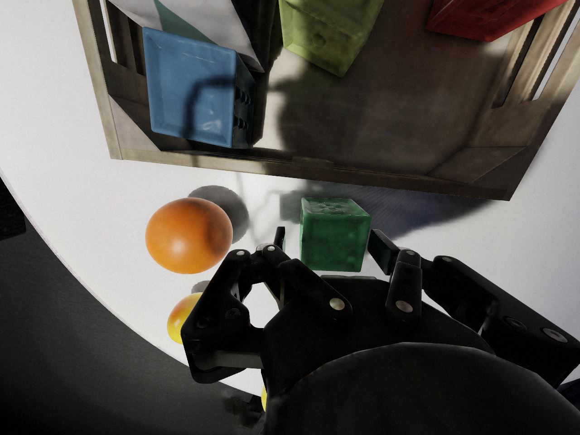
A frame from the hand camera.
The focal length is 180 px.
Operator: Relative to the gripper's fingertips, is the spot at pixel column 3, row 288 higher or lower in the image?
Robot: Lower.
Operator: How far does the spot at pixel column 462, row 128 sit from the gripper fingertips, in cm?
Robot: Approximately 15.6 cm.
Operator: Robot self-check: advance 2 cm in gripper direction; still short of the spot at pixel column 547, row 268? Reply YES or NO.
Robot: YES.
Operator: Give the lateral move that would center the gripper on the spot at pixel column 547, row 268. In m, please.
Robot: 0.275 m to the right.
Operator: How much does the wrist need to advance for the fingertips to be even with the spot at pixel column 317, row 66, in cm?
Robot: Approximately 2.9 cm.
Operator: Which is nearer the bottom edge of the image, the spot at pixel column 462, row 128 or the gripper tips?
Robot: The gripper tips.
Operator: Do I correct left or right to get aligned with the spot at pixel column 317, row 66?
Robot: Left.
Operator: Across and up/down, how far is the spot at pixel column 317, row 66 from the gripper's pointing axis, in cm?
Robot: 1.1 cm to the left and 13.9 cm up.
